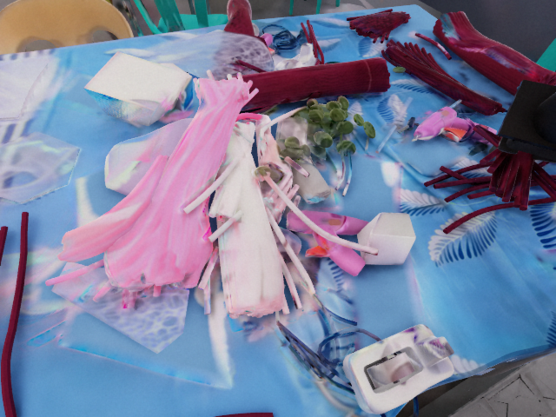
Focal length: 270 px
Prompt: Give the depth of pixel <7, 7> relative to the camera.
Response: ~757 mm

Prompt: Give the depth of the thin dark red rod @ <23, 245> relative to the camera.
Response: ~369 mm

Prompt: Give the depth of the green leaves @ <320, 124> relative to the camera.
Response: ~473 mm

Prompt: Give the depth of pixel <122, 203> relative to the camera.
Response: ~306 mm

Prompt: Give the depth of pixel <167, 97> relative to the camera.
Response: ~466 mm

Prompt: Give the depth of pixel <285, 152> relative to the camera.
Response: ~404 mm

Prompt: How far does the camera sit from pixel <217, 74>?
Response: ~548 mm

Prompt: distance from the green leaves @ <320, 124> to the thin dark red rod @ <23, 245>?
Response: ~478 mm

